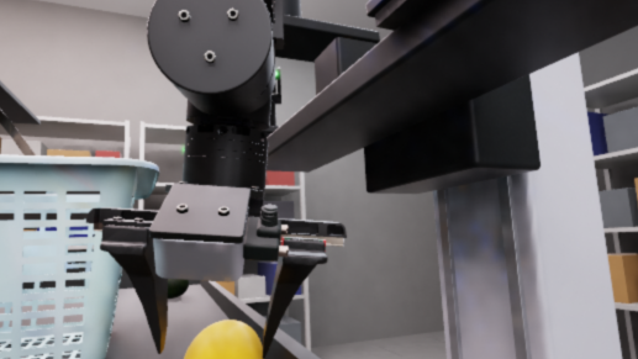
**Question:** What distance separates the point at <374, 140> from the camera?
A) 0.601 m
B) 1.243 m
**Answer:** A

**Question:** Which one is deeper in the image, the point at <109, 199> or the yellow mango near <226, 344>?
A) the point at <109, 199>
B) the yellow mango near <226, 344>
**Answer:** A

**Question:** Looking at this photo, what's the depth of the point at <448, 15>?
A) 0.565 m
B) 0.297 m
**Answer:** B

